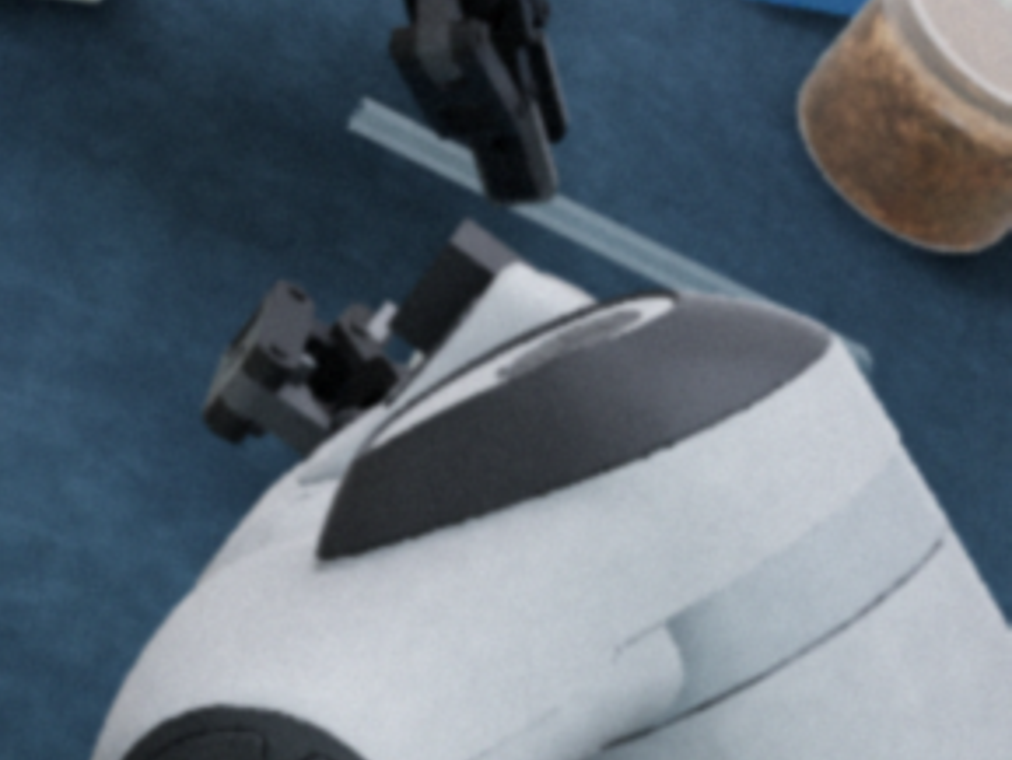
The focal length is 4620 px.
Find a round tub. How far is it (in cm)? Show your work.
Pixel: (961, 169)
Opposite edges: (829, 49), (987, 246)
Size in the image = sqrt((987 - 829)^2 + (246 - 49)^2) = 253 px
Actual size ≈ 8.2 cm
Distance = focal length * actual size / size in the image = 4620 * 8.2 / 253 = 149.7 cm
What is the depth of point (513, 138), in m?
1.382
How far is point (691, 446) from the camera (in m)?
0.889
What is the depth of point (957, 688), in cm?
90.0
